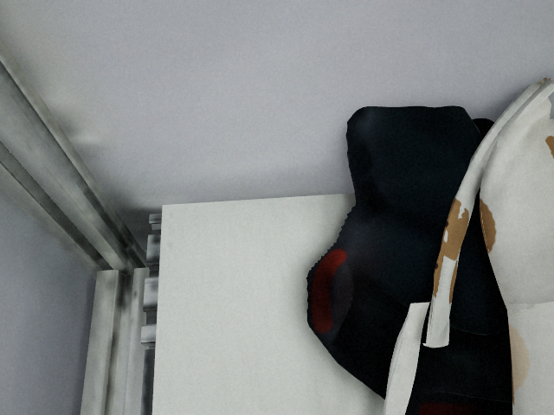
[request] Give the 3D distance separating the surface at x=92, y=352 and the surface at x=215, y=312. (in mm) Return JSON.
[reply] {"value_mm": 89}
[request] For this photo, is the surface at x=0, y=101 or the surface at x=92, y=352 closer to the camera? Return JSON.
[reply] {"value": "surface at x=0, y=101"}
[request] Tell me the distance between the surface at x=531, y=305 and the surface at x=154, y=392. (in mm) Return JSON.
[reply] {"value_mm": 191}
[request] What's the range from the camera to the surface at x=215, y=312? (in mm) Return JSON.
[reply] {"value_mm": 268}
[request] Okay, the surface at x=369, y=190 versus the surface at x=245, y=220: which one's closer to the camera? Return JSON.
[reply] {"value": "surface at x=369, y=190"}
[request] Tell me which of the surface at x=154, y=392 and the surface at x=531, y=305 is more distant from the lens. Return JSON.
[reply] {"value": "surface at x=154, y=392"}
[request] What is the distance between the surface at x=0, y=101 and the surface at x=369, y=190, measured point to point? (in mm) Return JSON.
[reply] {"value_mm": 174}
